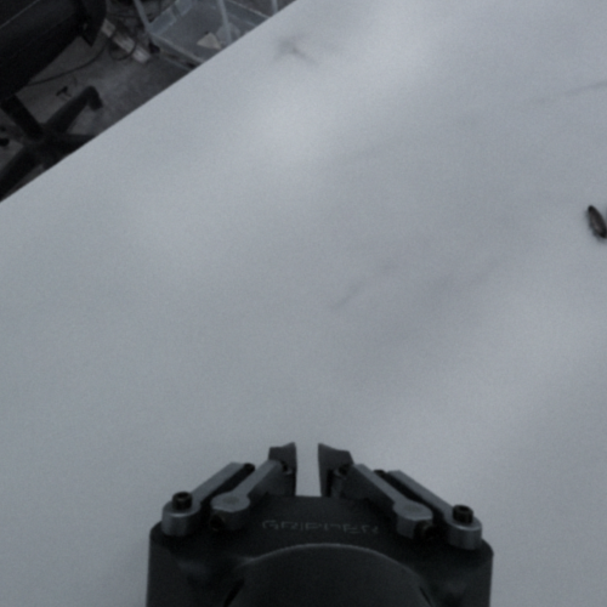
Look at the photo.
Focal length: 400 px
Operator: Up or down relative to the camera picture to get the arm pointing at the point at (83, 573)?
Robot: Shift down, then it points at the point at (83, 573).
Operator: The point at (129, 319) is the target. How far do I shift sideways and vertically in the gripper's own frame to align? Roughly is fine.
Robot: Aligning the claw with the point at (129, 319) in the end effector's frame takes 0.13 m left and 0.07 m up.
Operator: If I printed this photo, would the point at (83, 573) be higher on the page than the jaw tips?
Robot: No.
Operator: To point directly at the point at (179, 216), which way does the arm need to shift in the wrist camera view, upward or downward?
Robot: Head up to aim at the point at (179, 216).
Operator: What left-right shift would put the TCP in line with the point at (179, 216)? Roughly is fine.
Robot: Around 0.10 m left.
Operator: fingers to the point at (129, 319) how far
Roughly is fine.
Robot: The fingertips are 0.17 m from the point at (129, 319).
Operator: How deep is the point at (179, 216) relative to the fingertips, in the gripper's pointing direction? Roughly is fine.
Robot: Estimated 0.11 m.
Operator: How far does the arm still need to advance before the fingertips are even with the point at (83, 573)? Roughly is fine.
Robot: Roughly 0.02 m ahead of the tips.
